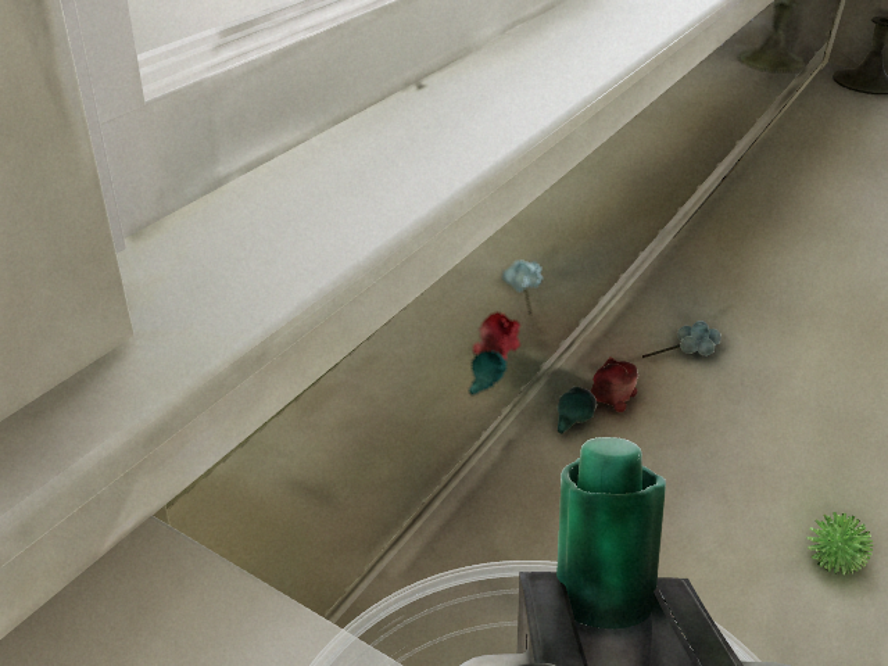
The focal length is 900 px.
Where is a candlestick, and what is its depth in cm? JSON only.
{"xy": [865, 77], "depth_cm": 128.4}
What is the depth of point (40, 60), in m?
0.236
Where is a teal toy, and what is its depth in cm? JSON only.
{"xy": [583, 407], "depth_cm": 68.4}
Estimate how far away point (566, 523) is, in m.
0.151
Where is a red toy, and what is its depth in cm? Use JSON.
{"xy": [613, 391], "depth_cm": 70.3}
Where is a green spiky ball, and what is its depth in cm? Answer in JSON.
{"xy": [837, 537], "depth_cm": 57.5}
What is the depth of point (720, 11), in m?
0.625
